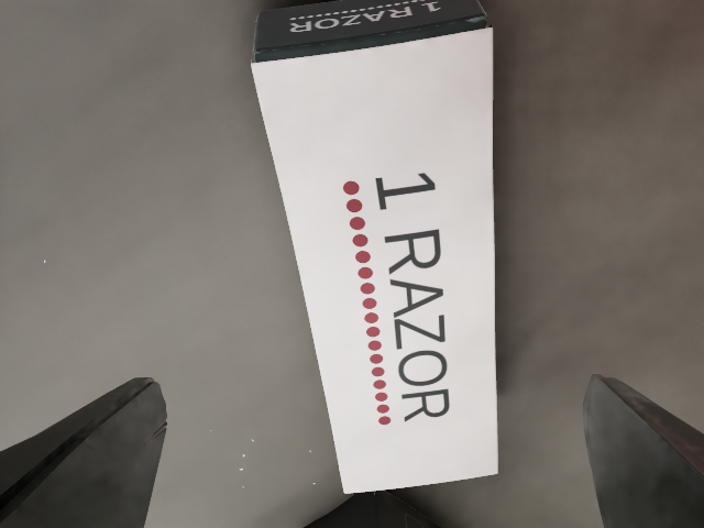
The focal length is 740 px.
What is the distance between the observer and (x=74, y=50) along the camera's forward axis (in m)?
0.205

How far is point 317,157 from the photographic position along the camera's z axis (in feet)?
0.625

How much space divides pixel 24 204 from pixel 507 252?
0.521 ft

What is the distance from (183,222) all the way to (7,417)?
0.379 ft

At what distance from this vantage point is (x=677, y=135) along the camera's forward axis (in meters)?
0.236

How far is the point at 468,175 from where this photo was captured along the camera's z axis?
0.196 meters

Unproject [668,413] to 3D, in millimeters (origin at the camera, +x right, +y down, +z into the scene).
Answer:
(52, 24, 122)

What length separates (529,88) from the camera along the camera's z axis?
0.222 metres

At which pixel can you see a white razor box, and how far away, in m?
(387, 152), 0.191 m

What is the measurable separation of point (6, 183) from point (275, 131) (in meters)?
0.097

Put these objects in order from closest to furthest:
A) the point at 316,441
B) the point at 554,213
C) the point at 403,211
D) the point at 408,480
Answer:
the point at 403,211 < the point at 554,213 < the point at 408,480 < the point at 316,441

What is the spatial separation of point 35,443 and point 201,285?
0.148m

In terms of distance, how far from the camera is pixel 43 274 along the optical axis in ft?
0.814

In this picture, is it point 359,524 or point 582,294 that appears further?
point 359,524

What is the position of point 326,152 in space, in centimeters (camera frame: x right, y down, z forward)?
(-0.7, -2.8, 19.0)

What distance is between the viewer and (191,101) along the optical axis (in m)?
0.217

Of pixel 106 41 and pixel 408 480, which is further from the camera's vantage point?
pixel 408 480

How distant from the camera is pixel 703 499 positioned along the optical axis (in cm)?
9.7
